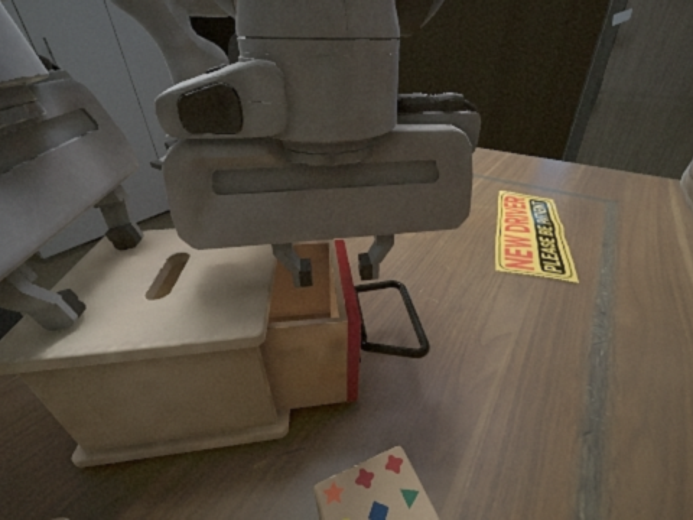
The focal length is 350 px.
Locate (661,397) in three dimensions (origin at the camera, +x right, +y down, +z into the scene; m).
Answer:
(0.274, 0.119, 0.275)

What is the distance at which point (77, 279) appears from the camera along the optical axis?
0.270 metres

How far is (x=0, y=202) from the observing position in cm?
19.1

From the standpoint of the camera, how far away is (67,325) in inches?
8.84

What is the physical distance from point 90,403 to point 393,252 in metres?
0.357

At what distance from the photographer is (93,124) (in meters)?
0.279

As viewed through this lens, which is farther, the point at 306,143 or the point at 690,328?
the point at 690,328

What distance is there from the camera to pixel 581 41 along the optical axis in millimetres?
1548

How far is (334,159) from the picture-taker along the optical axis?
8.01 inches

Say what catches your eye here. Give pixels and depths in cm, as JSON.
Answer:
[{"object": "light wooden box", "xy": [191, 344], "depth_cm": 21.1}]

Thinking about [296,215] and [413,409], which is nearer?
[296,215]

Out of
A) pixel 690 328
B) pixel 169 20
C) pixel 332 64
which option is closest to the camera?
pixel 332 64

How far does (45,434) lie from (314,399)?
8.20 inches

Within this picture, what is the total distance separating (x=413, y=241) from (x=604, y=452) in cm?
33.1

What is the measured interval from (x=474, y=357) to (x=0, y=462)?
1.244 feet

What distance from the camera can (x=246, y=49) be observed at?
17.8 cm

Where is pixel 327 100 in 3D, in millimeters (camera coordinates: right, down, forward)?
(-8, -79, 173)

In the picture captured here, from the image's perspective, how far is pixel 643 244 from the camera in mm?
476
